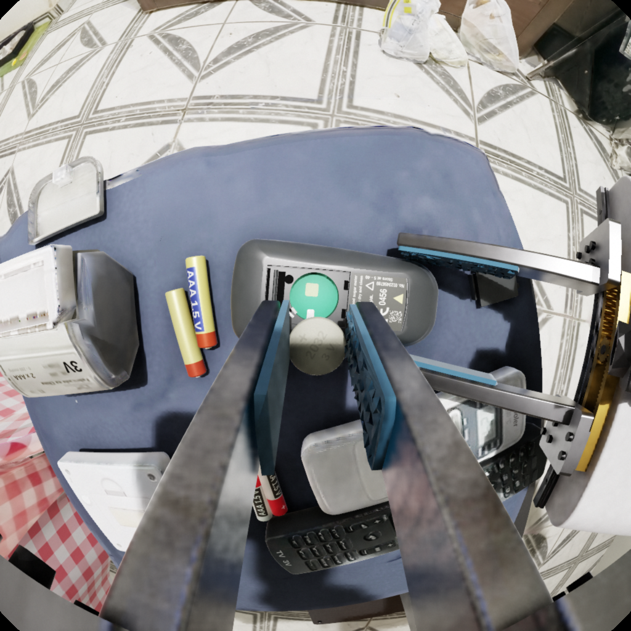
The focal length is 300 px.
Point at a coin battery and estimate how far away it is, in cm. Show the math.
Pixel: (319, 340)
Edge pixels: (318, 316), (318, 375)
Size in pixels = 375 - 316 = 59 px
Actual size: about 2.0 cm
Distance = focal length * actual size / size in pixels = 300 * 2.0 / 59 = 10.2 cm
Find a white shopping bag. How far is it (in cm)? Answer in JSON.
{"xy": [479, 36], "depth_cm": 57.8}
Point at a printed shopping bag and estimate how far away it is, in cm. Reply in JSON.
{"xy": [409, 26], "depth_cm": 54.1}
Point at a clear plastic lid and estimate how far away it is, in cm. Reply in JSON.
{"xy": [52, 210], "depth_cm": 12.2}
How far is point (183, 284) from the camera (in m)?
0.137
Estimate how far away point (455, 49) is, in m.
0.625
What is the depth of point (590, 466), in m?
0.070
